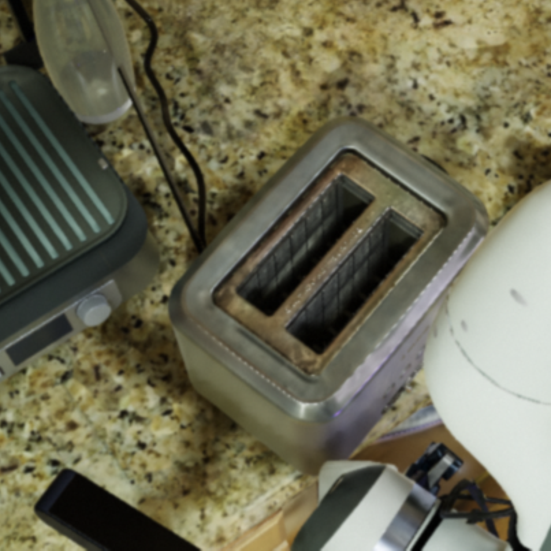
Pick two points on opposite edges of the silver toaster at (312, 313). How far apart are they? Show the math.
Actual size ≈ 29.8 cm
Opposite edges: (227, 415), (438, 164)
Apparent size = √((438 - 227)² + (415 - 164)²) = 328 px
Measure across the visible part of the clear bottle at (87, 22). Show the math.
Actual size ≈ 8.1 cm
Opposite edges: (37, 40), (117, 13)
Apparent size = √((117 - 37)² + (40 - 13)²) = 84 px
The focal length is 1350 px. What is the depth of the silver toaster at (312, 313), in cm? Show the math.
Distance from the camera = focal length × actual size / apparent size = 1350 × 29.8 / 328 = 122.7 cm
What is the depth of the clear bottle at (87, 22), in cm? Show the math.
Distance from the camera = focal length × actual size / apparent size = 1350 × 8.1 / 84 = 130.2 cm
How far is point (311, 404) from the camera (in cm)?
109.4
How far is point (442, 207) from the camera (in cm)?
117.6
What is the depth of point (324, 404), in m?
1.096
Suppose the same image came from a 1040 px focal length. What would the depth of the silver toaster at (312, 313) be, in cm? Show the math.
Distance from the camera = focal length × actual size / apparent size = 1040 × 29.8 / 328 = 94.5 cm
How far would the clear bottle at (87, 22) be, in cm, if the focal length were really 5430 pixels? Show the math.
Distance from the camera = focal length × actual size / apparent size = 5430 × 8.1 / 84 = 523.6 cm
